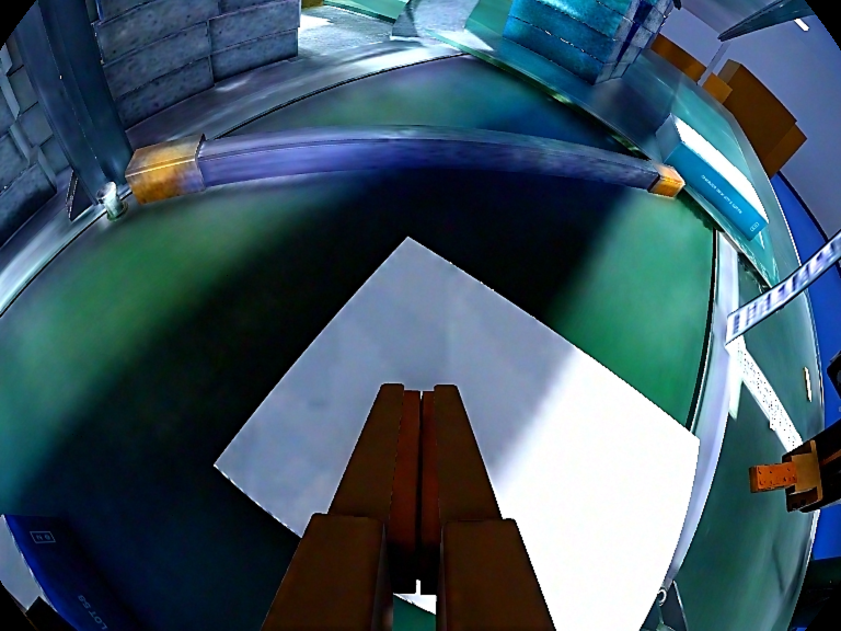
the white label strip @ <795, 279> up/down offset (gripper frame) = 22mm up.
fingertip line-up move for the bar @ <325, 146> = 60mm left, 84mm up.
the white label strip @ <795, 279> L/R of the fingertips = Right.
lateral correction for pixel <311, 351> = 36mm left.
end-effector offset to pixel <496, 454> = 24mm right, 34mm down, 29mm forward.
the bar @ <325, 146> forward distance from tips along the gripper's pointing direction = 151mm.
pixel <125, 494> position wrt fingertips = 134mm left, 69mm down, 14mm forward.
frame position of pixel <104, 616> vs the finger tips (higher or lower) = Lower.
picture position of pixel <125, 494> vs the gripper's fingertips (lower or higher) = Lower.
